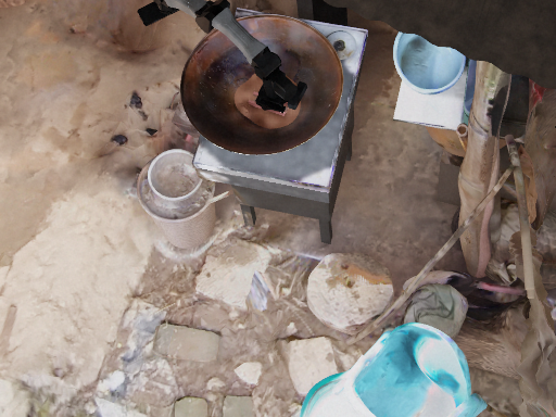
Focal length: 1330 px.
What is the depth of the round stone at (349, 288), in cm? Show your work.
True size: about 29.7 cm
Edge pixels: (319, 319), (377, 261)
Size in pixels = sqrt((377 - 319)^2 + (319 - 261)^2) = 82 px
Depth = focal length * true size / size in pixels = 1330 * 29.7 / 82 = 481.7 cm
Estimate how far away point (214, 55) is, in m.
4.35
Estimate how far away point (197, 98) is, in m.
4.29
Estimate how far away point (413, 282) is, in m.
4.41
